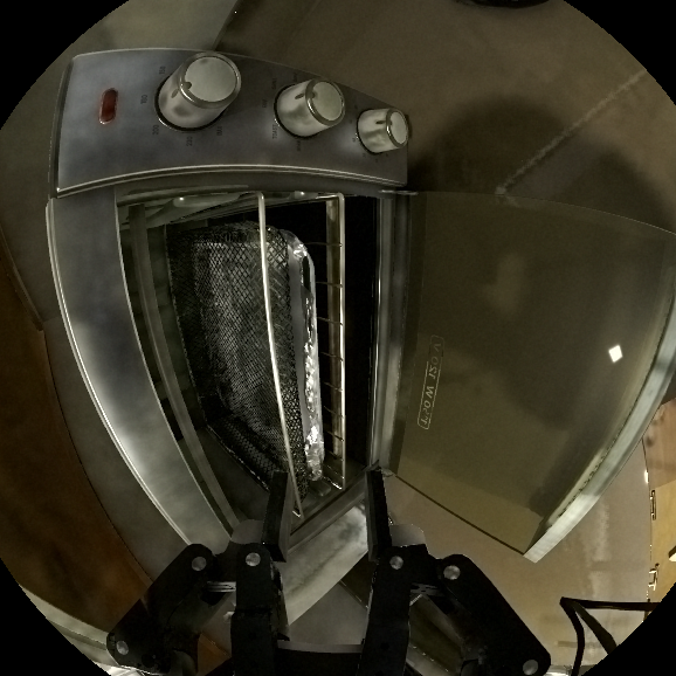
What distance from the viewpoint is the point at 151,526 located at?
0.372m

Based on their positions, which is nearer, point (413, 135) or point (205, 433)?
point (413, 135)

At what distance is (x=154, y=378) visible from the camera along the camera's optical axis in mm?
332

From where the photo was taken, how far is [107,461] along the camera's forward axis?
383 mm

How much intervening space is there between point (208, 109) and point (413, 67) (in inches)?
9.41

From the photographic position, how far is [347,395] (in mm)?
321

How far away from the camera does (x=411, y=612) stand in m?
0.502

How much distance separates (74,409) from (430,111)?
748 mm

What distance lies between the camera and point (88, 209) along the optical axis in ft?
0.262

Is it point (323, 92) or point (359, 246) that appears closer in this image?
point (323, 92)

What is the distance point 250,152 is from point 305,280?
9.6 centimetres

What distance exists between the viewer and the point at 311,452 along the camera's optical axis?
0.255 meters

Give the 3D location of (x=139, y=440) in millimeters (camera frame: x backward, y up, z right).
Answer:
(-125, -57, -114)

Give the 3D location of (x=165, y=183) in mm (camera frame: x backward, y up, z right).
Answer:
(-102, 74, -83)

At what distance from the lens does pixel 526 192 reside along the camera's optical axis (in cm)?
17.0

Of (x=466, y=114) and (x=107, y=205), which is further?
(x=466, y=114)

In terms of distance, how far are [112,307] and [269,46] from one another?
0.424 metres
